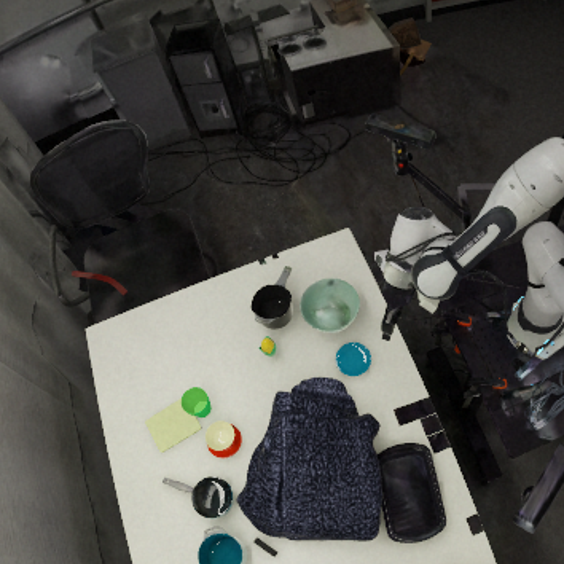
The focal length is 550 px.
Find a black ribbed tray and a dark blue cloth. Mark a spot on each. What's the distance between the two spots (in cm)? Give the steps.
Black ribbed tray: at (413, 510), depth: about 132.7 cm
Dark blue cloth: at (333, 475), depth: about 127.1 cm
Difference in the image plane: about 24.6 cm
Depth difference = 132.7 - 127.1 = 5.6 cm
Total distance = sqrt(difference in the image plane^2 + depth difference^2) = sqrt(24.6^2 + 5.6^2) = 25.2 cm
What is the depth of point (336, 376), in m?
1.52
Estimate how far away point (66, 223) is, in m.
2.17
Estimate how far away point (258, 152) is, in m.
2.93
